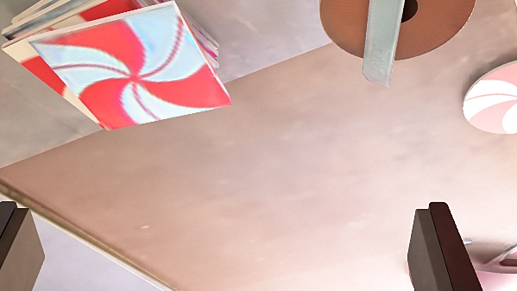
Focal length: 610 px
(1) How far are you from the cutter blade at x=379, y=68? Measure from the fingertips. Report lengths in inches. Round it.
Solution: 8 inches
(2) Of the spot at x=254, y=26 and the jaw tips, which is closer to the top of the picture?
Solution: The spot at x=254, y=26
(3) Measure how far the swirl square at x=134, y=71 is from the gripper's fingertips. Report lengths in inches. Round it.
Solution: 11 inches
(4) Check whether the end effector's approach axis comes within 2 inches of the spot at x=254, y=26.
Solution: No
